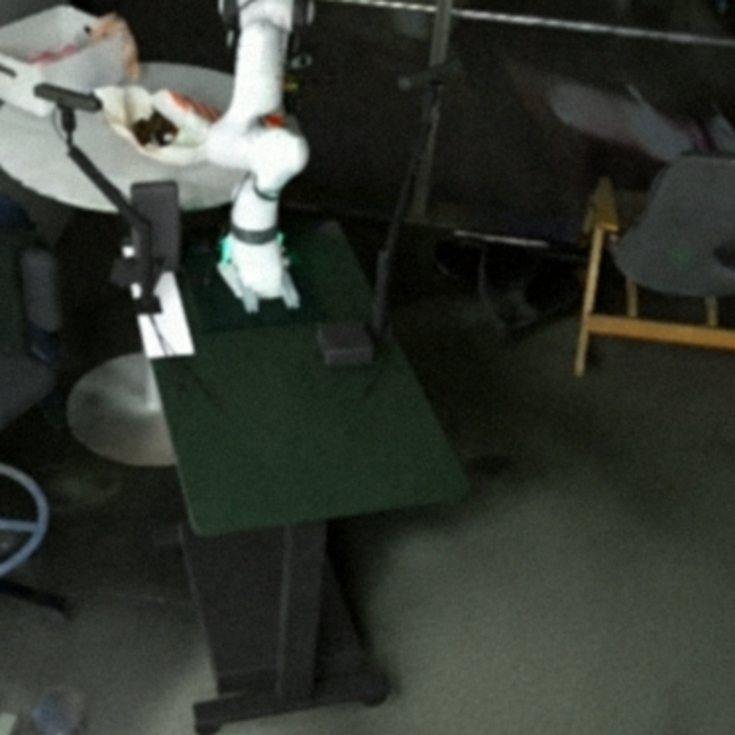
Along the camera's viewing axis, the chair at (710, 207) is 4.17m out.
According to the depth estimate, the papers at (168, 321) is 3.03m from the camera.
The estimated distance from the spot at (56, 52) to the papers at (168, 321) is 1.22m.
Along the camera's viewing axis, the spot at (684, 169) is 4.09m out.
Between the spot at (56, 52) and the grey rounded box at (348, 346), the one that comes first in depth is the grey rounded box at (348, 346).
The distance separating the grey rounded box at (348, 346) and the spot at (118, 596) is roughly 1.25m.
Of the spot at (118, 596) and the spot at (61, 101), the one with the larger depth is the spot at (118, 596).
